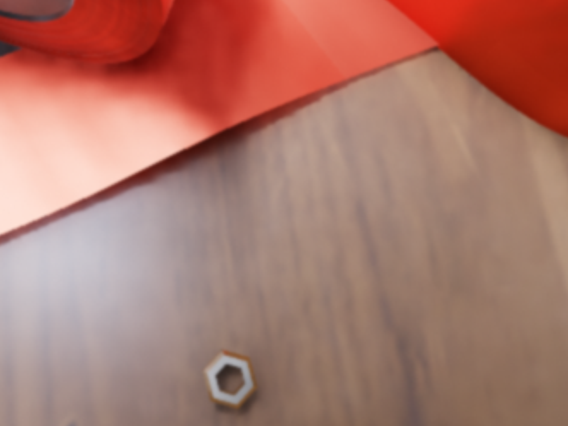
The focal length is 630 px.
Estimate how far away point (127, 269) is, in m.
0.133
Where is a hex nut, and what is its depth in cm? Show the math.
Location: (247, 378)
Edge pixels: (210, 400), (249, 357)
Size in pixels = √((249 - 210)² + (400 - 357)²) = 58 px
Real size ≈ 1.1 cm
Depth = focal length × real size / size in pixels = 630 × 1.1 / 58 = 11.9 cm
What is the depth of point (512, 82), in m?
0.139
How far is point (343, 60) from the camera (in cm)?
14.5
